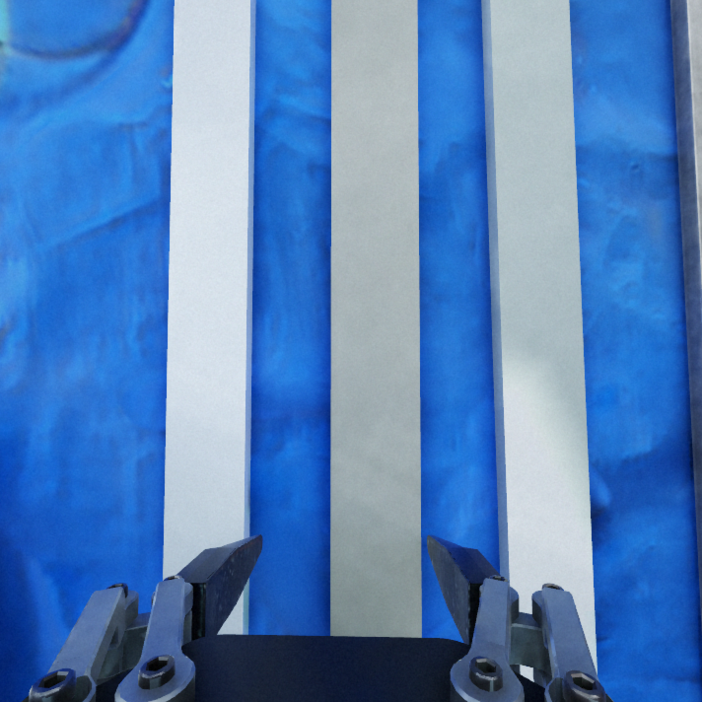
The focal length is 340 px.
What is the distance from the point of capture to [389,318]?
19.7 centimetres

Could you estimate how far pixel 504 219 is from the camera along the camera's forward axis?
21.0 cm

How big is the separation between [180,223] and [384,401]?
15.9 centimetres

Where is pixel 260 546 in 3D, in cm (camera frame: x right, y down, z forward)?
(-4.2, 9.3, 14.3)

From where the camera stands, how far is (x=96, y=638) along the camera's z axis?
0.181 ft

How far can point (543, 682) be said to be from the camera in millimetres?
69

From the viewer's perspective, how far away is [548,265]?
0.204m

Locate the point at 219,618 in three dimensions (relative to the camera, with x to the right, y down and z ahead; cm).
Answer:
(-4.3, 8.8, 9.6)

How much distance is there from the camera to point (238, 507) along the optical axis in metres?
0.182

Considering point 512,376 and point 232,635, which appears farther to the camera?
point 512,376

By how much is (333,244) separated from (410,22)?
13.8 centimetres

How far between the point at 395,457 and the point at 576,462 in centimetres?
10.3

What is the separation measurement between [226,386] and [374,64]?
0.207m

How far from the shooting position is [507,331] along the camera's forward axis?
0.644 feet

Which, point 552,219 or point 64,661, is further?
point 552,219

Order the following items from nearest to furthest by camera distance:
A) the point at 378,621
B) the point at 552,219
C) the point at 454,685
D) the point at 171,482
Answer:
the point at 454,685 → the point at 378,621 → the point at 171,482 → the point at 552,219

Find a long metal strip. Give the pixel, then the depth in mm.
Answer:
(384, 375), 191 mm

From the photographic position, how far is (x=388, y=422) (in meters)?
0.185

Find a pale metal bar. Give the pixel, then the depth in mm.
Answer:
(537, 468), 180 mm
